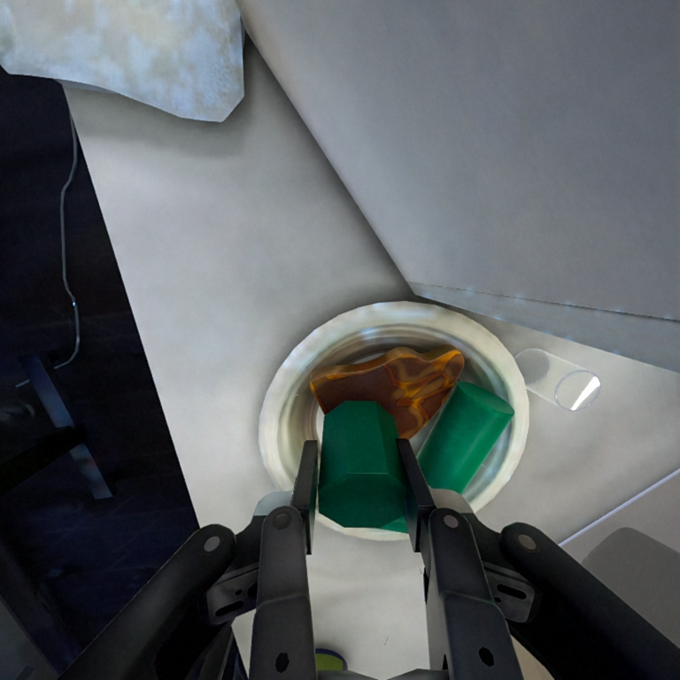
[INFO] point x=575, y=128 depth estimate: 1.0 inches.
[INFO] the clear cylinder at x=571, y=377 depth estimate: 4.6 inches.
[INFO] the green cylinder at x=484, y=411 depth estimate: 4.7 inches.
[INFO] the green eight sided block at x=359, y=442 depth estimate: 4.2 inches.
[INFO] point x=212, y=383 depth estimate: 6.0 inches.
[INFO] point x=586, y=281 depth estimate: 1.3 inches.
[INFO] distance from camera to point x=143, y=438: 40.3 inches.
